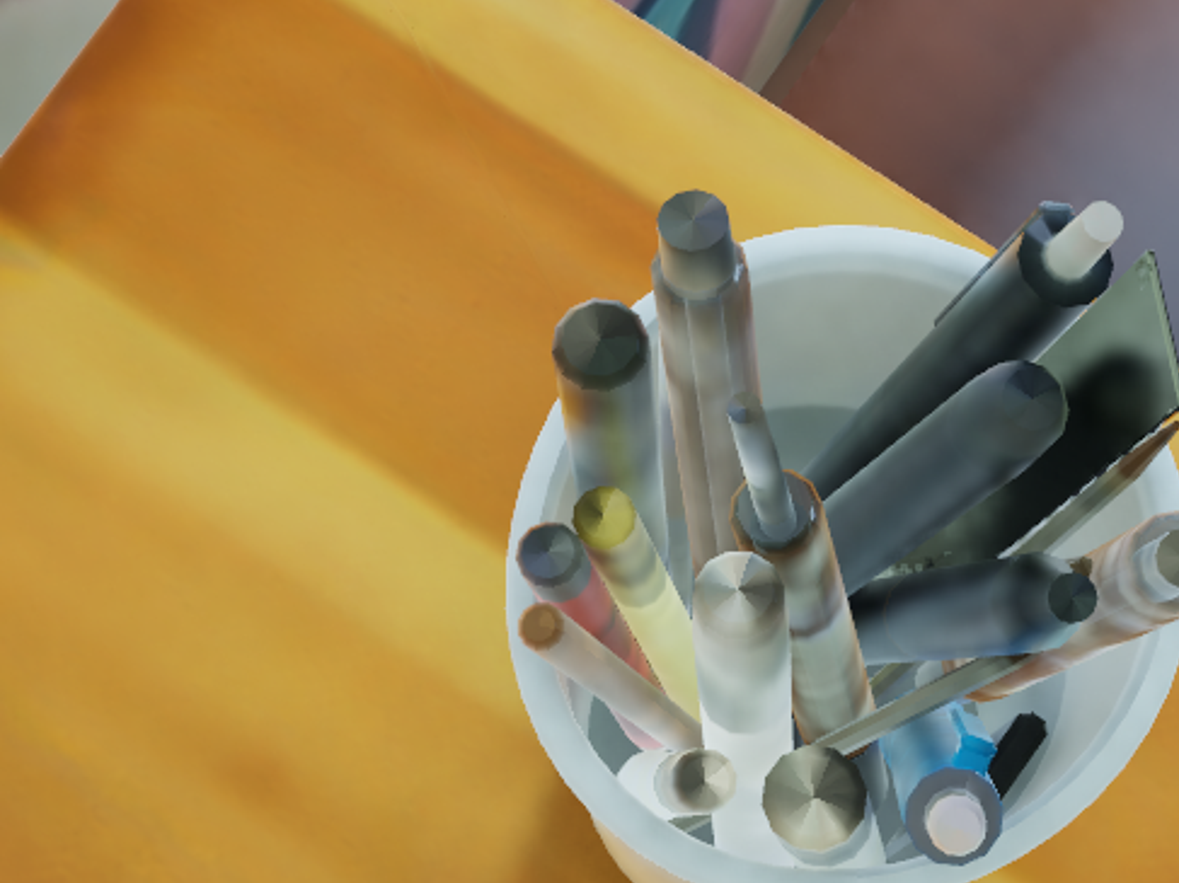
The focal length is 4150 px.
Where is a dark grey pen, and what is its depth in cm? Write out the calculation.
Position in the image: (894, 487)
Opposite edges: (907, 432), (969, 509)
Apparent span = sqrt((969 - 907)^2 + (509 - 432)^2) = 99 px
True span ≈ 1.0 cm
Depth = focal length * true span / apparent span = 4150 * 1.0 / 99 = 41.9 cm
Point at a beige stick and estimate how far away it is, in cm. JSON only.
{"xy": [679, 731], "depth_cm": 47.8}
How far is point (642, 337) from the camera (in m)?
0.388
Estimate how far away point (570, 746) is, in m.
0.421
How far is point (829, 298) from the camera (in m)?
0.445
